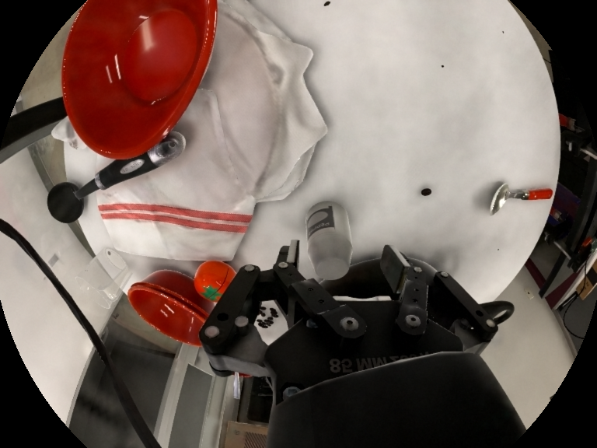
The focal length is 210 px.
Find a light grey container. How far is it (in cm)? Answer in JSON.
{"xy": [336, 249], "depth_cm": 16.0}
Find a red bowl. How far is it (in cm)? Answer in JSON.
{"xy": [112, 112], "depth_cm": 12.0}
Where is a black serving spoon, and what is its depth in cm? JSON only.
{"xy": [72, 200], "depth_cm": 20.8}
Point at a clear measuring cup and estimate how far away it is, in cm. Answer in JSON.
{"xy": [103, 276], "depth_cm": 23.4}
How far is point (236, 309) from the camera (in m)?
0.082
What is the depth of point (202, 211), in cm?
21.0
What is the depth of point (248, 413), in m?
0.571
